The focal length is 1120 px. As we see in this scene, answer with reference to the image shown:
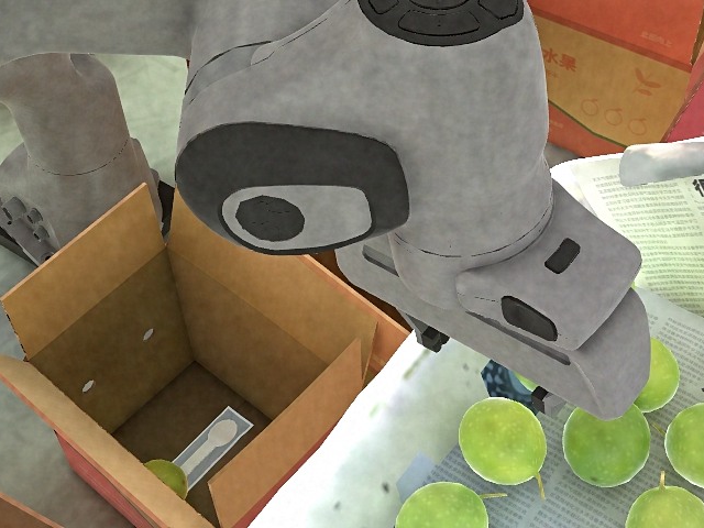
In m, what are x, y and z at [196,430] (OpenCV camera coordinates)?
(-0.162, 0.173, 1.163)

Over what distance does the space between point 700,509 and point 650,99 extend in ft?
2.291

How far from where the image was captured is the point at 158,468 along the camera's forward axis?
1.073m

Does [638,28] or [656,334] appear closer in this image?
[656,334]

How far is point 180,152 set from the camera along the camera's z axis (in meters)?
0.519

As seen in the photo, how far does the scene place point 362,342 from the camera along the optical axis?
94.0cm

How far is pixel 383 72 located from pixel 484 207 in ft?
0.303

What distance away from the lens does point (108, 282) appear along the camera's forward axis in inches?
40.50

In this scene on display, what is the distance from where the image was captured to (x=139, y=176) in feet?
4.130

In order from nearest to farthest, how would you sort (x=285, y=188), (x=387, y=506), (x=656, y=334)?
(x=285, y=188) → (x=387, y=506) → (x=656, y=334)

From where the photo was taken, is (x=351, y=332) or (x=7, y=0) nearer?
(x=7, y=0)

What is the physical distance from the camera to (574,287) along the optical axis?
21.78 inches

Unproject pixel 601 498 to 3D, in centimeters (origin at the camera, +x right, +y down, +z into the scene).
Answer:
(16.1, 15.2, 72.8)

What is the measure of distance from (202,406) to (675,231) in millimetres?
574

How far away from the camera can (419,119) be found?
486 mm

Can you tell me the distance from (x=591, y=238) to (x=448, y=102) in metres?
0.132

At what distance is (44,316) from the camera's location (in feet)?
3.221
